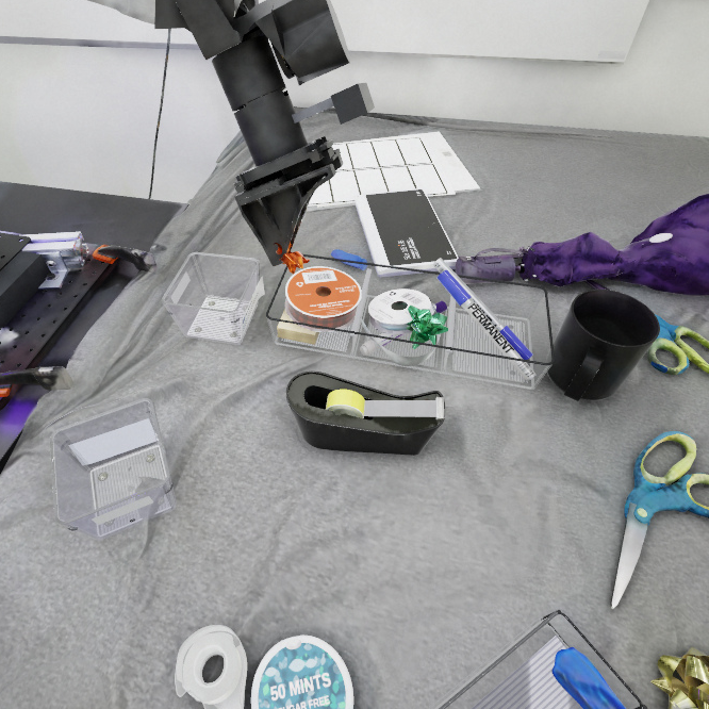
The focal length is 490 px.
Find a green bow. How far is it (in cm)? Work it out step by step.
Position in the image: (421, 325)
Edges: (407, 322), (448, 329)
Apparent span = √((448 - 407)² + (329 - 322)²) = 42 px
Actual span ≈ 4.9 cm
Distance from the camera = focal length · actual span / apparent span = 490 · 4.9 / 42 = 57.2 cm
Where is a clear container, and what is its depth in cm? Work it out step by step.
Position in the image: (209, 303)
Edges: (167, 289), (257, 303)
Apparent span = √((257 - 167)² + (303 - 289)²) = 91 px
Actual span ≈ 12.1 cm
Distance from the camera = focal length · actual span / apparent span = 490 · 12.1 / 91 = 65.2 cm
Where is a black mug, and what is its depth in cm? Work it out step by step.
Position in the image: (593, 357)
Edges: (561, 390), (631, 297)
Apparent span = √((631 - 561)² + (390 - 297)²) = 116 px
Actual span ≈ 12.5 cm
Distance from the camera = focal length · actual span / apparent span = 490 · 12.5 / 116 = 52.8 cm
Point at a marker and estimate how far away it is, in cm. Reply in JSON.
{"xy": [490, 328], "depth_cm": 59.0}
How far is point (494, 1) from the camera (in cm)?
89.2
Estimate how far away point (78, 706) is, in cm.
39.0
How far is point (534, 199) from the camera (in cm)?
83.7
